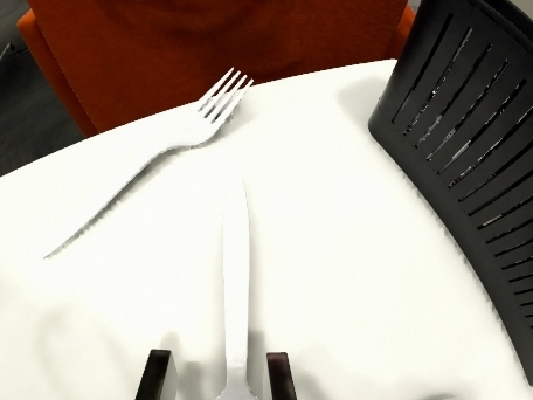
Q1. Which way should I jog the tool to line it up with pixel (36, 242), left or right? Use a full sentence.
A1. The lateral correction needed for pixel (36, 242) is to the left.

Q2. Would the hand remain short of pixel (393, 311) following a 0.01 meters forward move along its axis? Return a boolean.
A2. True

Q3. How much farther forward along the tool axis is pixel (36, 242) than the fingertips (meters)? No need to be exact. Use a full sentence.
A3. The along-axis distance from the fingertips to pixel (36, 242) works out to 0.05 meters.

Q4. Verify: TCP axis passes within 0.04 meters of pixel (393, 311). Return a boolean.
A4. False

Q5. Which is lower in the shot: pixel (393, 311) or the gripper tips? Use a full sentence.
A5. The gripper tips are lower in the shot.

